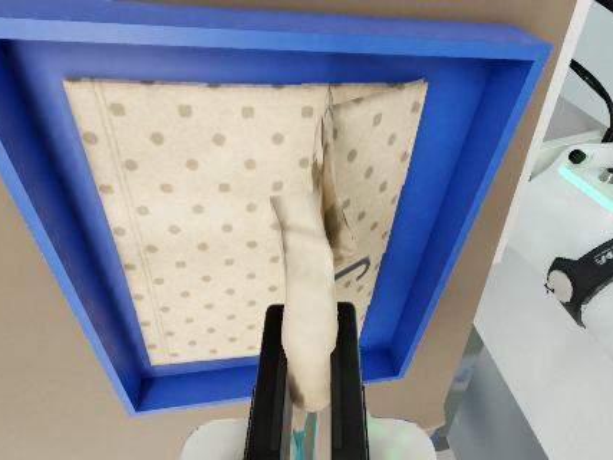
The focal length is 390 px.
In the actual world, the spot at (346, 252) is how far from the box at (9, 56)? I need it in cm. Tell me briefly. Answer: Around 21.2 cm, point to point.
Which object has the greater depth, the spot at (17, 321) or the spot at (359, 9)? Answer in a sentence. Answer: The more distant is the spot at (17, 321).
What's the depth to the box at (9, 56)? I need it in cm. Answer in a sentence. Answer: Its depth is about 20.2 cm.
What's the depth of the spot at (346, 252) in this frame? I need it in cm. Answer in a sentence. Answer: It's roughly 9.4 cm from the lens.
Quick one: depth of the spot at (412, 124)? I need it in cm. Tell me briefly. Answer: Close to 25.6 cm.
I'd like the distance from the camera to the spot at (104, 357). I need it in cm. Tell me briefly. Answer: Roughly 32.0 cm.
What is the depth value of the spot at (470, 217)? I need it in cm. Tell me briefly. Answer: 28.0 cm or so.
